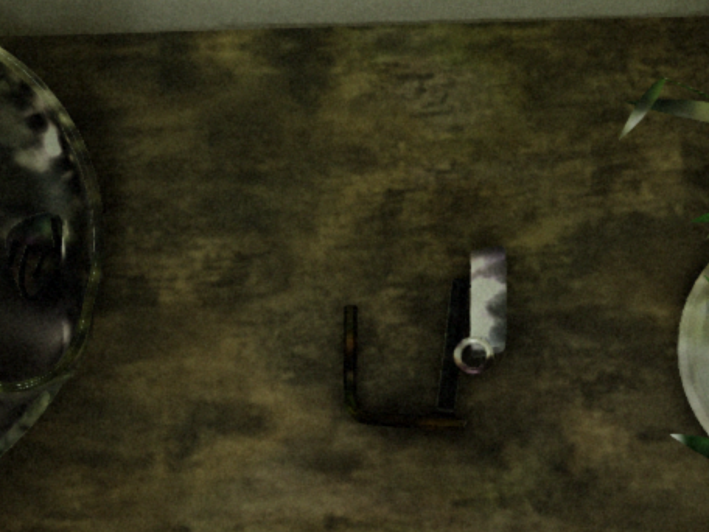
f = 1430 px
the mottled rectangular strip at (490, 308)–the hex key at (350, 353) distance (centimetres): 8
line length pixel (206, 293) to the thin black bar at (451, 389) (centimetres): 15
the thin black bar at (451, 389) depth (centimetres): 75
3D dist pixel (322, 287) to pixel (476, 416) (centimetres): 11
